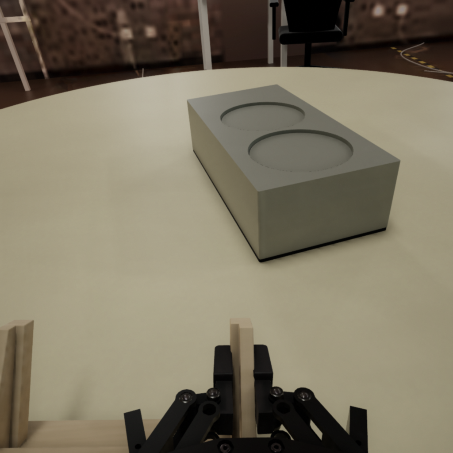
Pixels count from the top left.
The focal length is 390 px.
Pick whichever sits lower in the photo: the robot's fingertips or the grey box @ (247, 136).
In the photo, the robot's fingertips appear lower than the grey box @ (247, 136).
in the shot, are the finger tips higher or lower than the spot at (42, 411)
The finger tips are higher in the shot.
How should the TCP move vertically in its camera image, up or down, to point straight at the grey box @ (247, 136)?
It's up.
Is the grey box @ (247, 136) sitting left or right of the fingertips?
I'm going with right.
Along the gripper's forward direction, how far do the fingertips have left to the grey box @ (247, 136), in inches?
Roughly 9.3 inches ahead of the tips.
